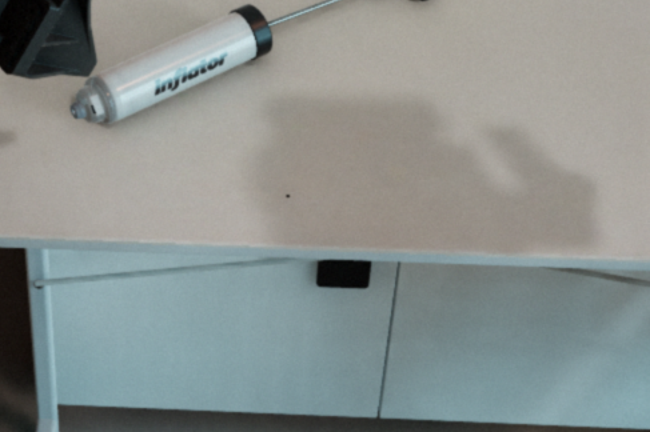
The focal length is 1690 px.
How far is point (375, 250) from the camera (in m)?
1.064
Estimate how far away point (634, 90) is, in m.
1.171
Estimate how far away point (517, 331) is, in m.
1.761
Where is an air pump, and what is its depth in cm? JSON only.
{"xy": [112, 100], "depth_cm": 111.6}
